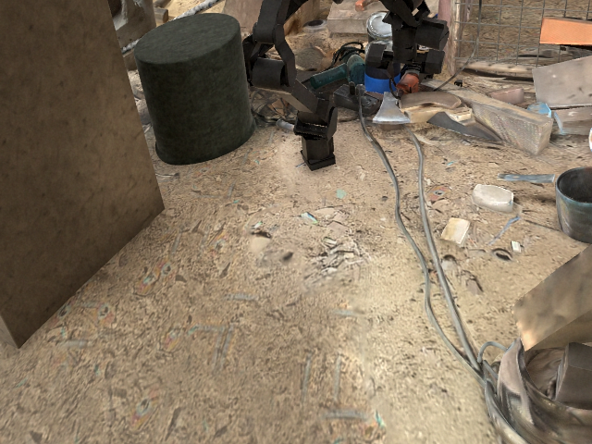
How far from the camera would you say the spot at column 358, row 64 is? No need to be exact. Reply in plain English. That's 1.9 m.
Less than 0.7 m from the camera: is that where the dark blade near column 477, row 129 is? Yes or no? No
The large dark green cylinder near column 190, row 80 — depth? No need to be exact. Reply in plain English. The camera is 1.6 m from the large dark green cylinder near column 190, row 80.
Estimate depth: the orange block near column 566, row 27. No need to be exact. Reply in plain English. The depth is 1.7 m.
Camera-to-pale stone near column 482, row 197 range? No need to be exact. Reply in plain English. Its depth is about 1.5 m.
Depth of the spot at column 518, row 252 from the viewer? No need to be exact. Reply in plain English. It's roughly 1.4 m from the lens.
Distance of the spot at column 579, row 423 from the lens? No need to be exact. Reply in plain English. About 1.0 m from the camera.
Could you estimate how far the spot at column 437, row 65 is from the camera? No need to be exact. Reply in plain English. The camera is 1.7 m from the spot at column 437, row 65.
